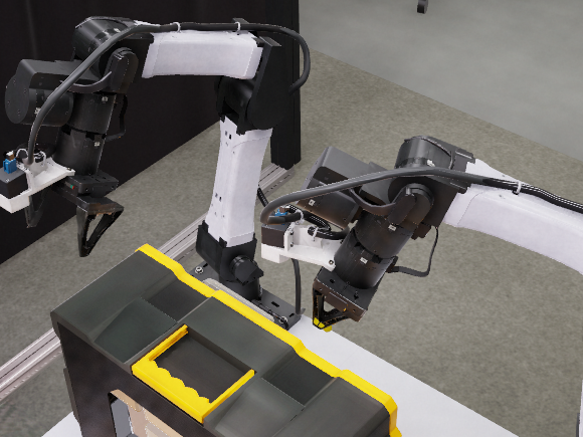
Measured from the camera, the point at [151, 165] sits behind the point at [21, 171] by one hundred seventy centimetres.
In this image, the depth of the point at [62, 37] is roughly two hundred forty-seven centimetres.
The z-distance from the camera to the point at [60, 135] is one hundred twenty-nine centimetres.
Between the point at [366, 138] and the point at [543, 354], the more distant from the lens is the point at [366, 138].
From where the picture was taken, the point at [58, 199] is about two hundred seventy-one centimetres away.
